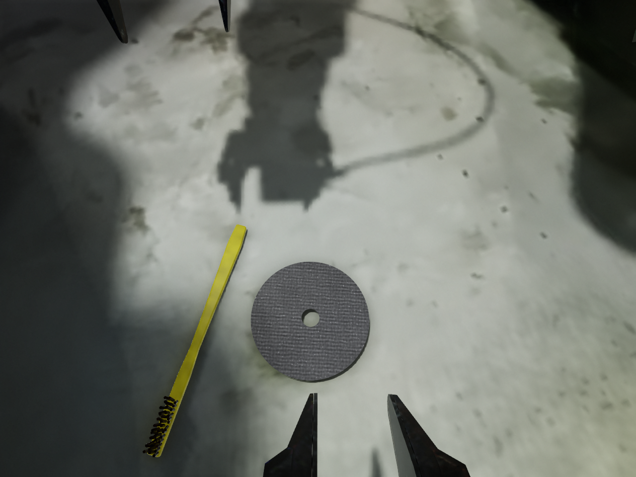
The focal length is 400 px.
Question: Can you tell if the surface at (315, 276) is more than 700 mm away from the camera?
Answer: No.

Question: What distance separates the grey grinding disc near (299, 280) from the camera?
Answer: 367 mm from the camera.

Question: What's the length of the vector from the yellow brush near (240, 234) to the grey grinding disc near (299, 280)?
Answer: It's about 74 mm.

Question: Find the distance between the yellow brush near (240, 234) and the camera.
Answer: I'd say 384 mm.

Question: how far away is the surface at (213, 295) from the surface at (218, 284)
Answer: About 10 mm, straight-line.

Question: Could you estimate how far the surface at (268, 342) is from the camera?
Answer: The surface at (268, 342) sits about 344 mm away.

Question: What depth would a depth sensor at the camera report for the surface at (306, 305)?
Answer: Somewhere near 358 mm.

